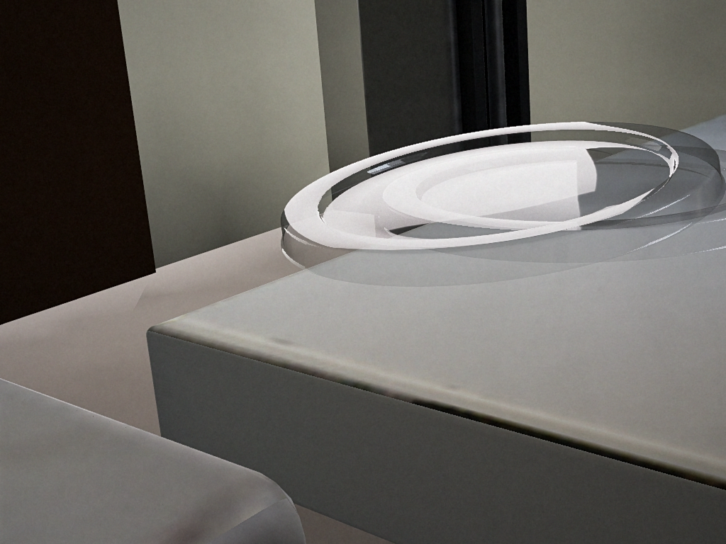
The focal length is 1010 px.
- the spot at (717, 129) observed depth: 0.419 meters
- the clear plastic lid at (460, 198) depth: 0.280 meters
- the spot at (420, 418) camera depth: 0.179 meters
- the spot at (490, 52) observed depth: 0.837 meters
